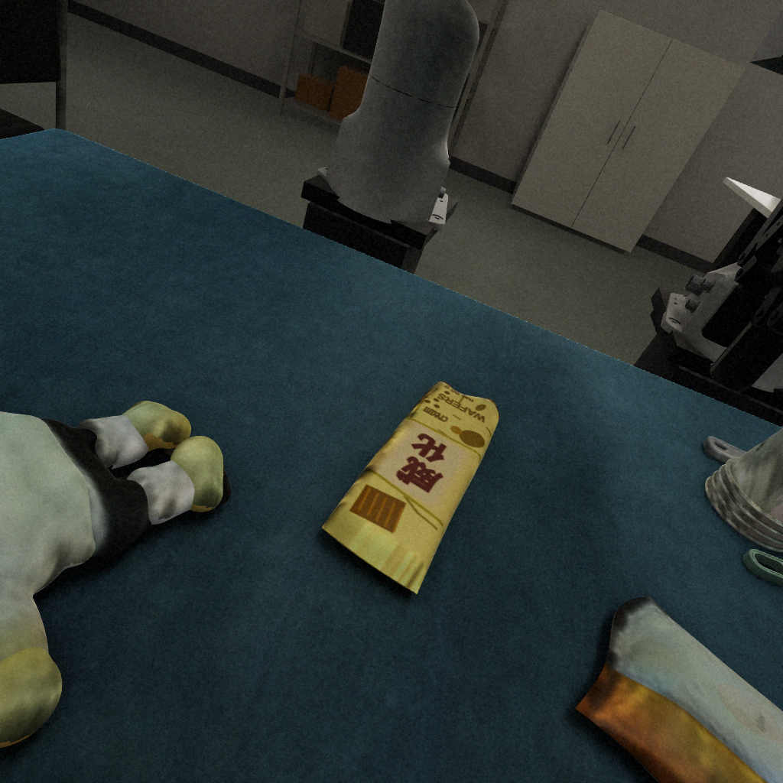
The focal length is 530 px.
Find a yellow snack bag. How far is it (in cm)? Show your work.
Position in the image: (432, 474)
Edges: (373, 457), (461, 500)
Size in pixels = sqrt((461 - 373)^2 + (500 - 457)^2) = 98 px
Actual size ≈ 5.9 cm
Distance = focal length * actual size / size in pixels = 530 * 5.9 / 98 = 31.9 cm
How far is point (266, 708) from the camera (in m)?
0.221
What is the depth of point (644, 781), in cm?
24.6
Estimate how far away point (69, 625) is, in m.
0.221
